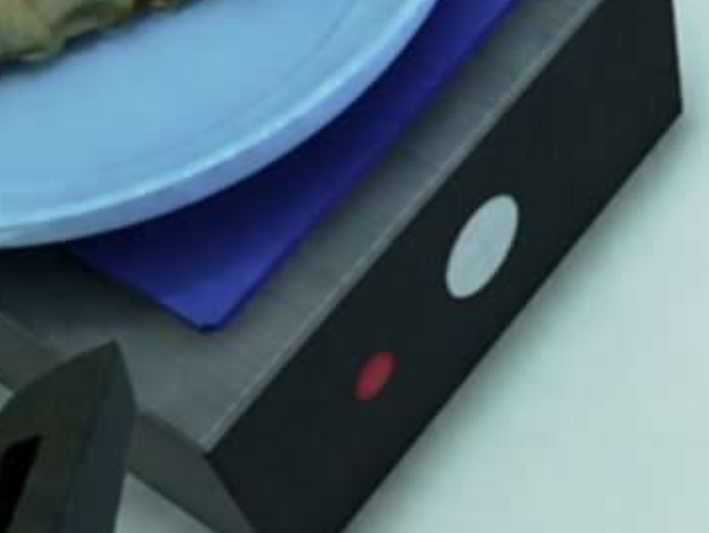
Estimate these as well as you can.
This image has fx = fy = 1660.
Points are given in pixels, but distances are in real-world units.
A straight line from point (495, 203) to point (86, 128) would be 91 millimeters long.
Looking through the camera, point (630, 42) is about 396 millimeters away.
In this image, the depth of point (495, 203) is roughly 380 millimeters.
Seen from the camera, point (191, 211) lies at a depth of 358 millimeters.
